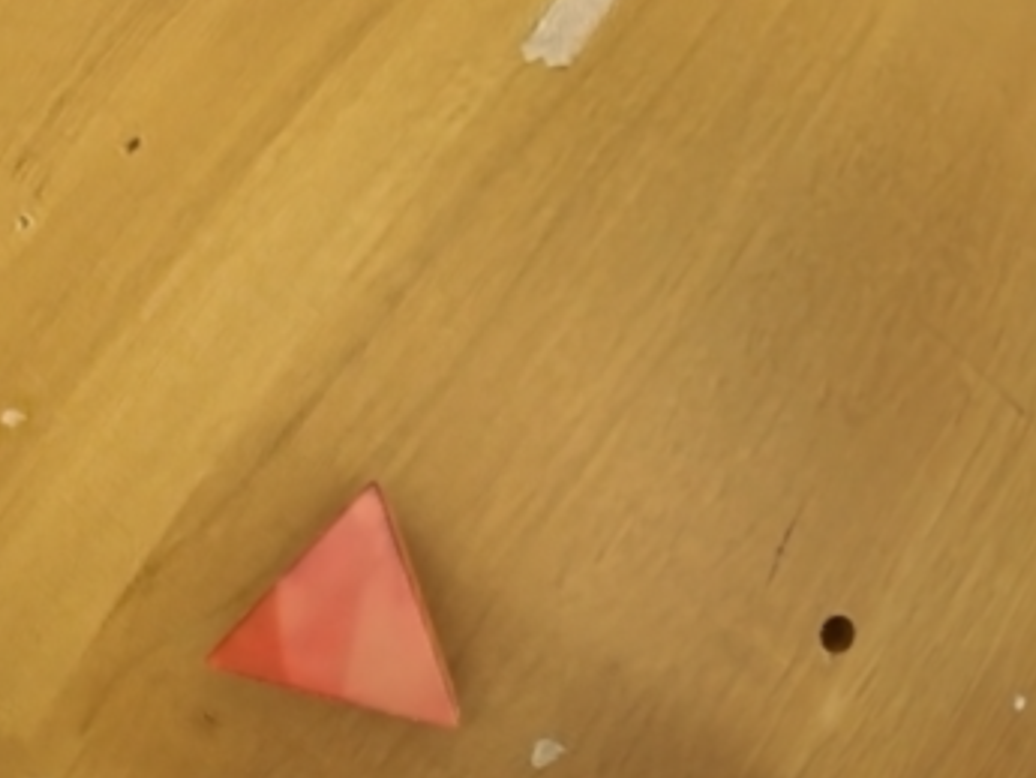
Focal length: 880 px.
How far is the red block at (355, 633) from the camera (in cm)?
15.8
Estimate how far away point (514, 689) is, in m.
0.191
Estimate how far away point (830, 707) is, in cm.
19.1
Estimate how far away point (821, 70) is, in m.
0.205
